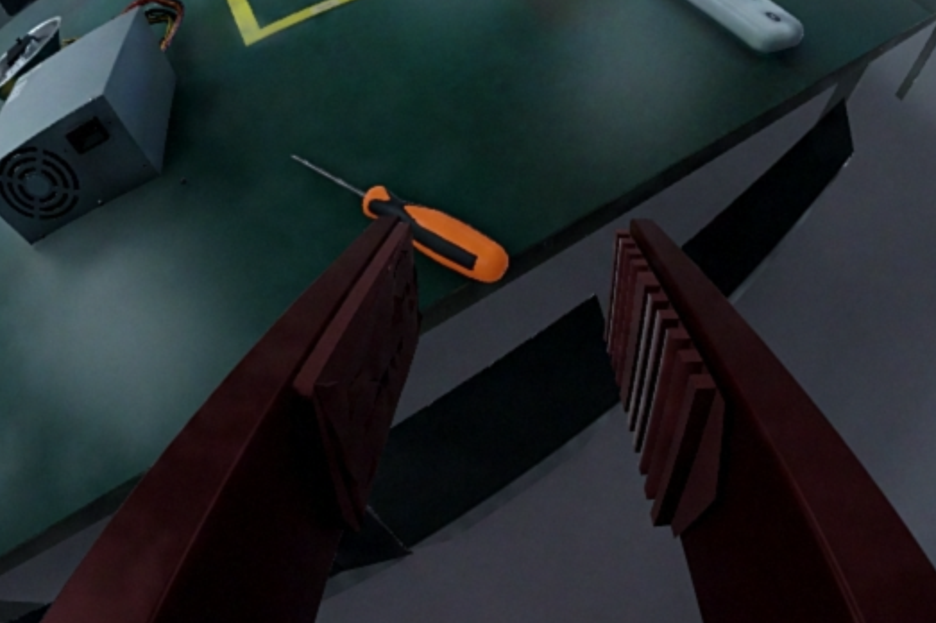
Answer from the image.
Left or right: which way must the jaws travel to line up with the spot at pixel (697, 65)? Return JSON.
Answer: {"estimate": "right"}
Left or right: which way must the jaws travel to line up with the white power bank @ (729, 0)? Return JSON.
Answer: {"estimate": "right"}
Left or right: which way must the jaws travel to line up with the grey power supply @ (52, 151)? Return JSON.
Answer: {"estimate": "left"}
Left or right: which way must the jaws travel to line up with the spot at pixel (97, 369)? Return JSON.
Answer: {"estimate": "left"}
